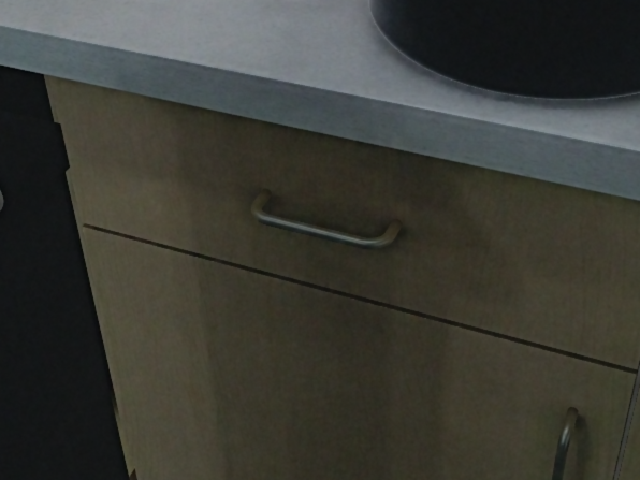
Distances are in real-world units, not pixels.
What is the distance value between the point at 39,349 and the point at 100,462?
11.7 centimetres

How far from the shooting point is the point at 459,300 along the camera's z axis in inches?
29.23

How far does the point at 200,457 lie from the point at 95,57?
44.1cm

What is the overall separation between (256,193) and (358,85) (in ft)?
0.486

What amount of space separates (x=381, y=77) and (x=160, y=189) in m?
0.225

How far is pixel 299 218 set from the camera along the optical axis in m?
0.758

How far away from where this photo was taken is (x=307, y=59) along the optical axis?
0.671 meters

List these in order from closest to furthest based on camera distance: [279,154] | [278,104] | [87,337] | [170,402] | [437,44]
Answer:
[87,337] → [437,44] → [278,104] → [279,154] → [170,402]

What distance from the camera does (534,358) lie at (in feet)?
2.450

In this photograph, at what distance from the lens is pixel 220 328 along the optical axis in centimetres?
86.8

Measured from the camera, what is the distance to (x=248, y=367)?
88.5 centimetres

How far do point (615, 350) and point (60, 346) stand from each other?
0.372 metres

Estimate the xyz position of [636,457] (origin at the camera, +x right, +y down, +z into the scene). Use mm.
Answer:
(229, 158, 765)

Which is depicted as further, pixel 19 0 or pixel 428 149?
pixel 19 0

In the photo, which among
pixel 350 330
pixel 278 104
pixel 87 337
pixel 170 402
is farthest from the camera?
pixel 170 402

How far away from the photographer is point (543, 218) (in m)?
0.671

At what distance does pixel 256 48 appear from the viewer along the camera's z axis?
2.244ft

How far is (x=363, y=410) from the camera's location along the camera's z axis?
858 millimetres

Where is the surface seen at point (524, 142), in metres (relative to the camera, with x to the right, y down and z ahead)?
(0.118, -0.056, 0.608)

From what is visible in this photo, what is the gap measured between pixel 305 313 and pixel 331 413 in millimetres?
110

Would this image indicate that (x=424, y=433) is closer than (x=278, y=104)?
No

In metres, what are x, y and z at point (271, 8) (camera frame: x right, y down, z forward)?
(-0.034, -0.160, 0.728)

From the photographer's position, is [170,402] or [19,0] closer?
[19,0]
